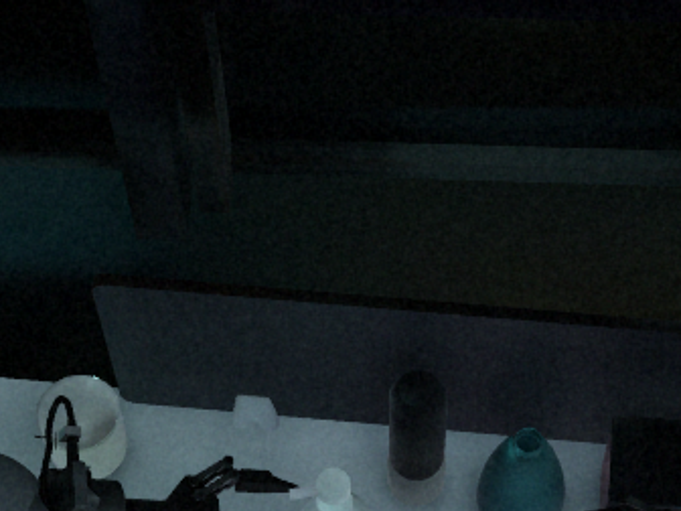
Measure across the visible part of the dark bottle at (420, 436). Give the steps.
Real size ≈ 5.1 cm
Edges: (389, 436), (445, 437)
Apparent size = √((445 − 389)² + (437 − 436)²) = 56 px
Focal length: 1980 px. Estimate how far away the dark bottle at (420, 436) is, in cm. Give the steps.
Depth = focal length × real size / apparent size = 1980 × 5.1 / 56 = 180.3 cm
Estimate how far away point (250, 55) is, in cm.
229.4
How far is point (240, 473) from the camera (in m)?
1.723
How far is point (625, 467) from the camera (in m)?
1.899
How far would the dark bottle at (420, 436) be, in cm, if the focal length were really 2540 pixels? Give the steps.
Depth = focal length × real size / apparent size = 2540 × 5.1 / 56 = 231.3 cm
